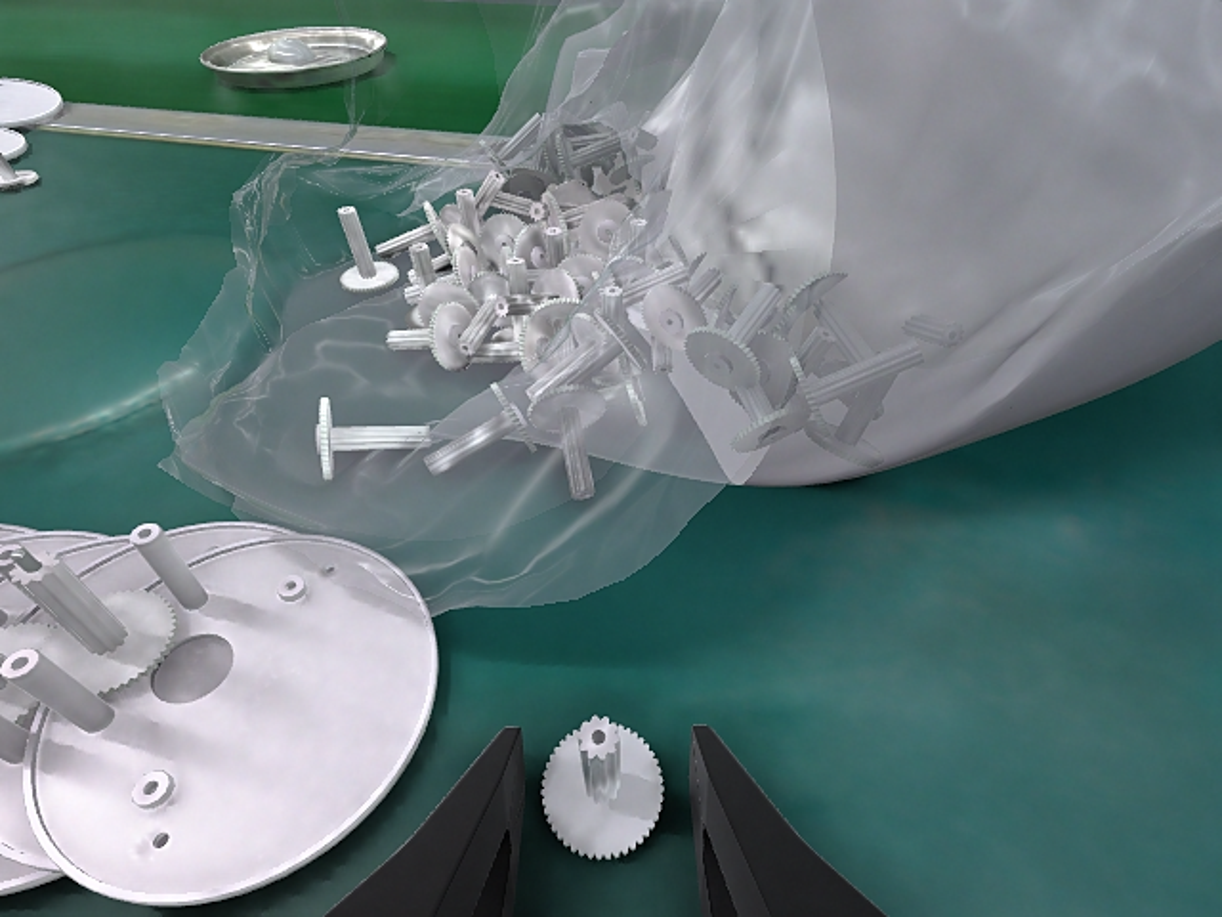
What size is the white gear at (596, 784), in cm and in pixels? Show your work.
Physical span ≈ 2.0 cm
Opposite edges: (559, 747), (649, 836)
Apparent span = √((649 - 559)² + (836 - 747)²) = 127 px
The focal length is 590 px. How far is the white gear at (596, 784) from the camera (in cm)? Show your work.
Depth = focal length × physical span / apparent span = 590 × 2.0 / 127 = 9.3 cm
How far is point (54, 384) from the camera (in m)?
0.182
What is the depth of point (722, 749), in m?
0.088
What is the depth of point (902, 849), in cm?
9.6
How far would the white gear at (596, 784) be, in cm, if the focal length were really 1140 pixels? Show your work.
Depth = focal length × physical span / apparent span = 1140 × 2.0 / 127 = 18.0 cm
